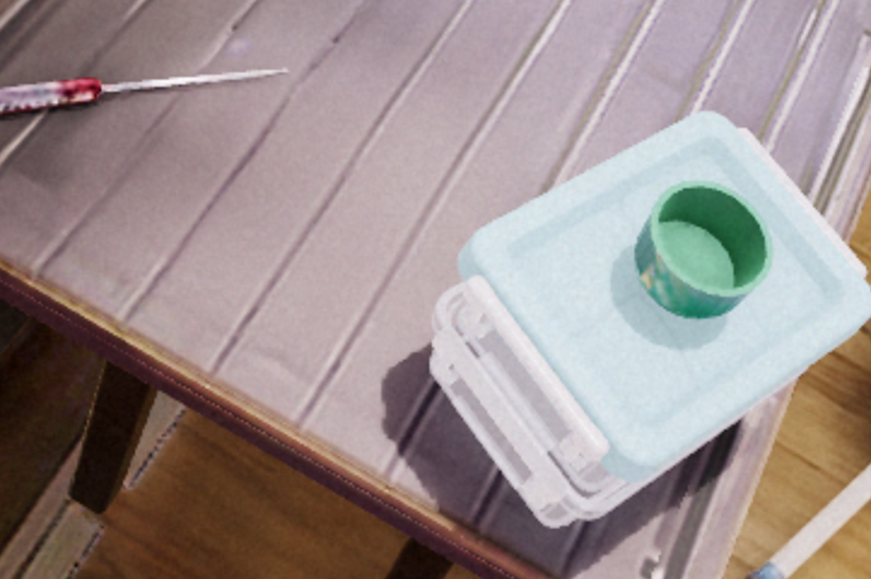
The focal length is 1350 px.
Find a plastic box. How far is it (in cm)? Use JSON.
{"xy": [503, 375], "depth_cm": 44.1}
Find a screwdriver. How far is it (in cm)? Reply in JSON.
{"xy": [8, 97], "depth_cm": 48.2}
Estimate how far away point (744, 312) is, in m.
0.434
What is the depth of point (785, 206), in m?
0.451
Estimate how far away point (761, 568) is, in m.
1.162
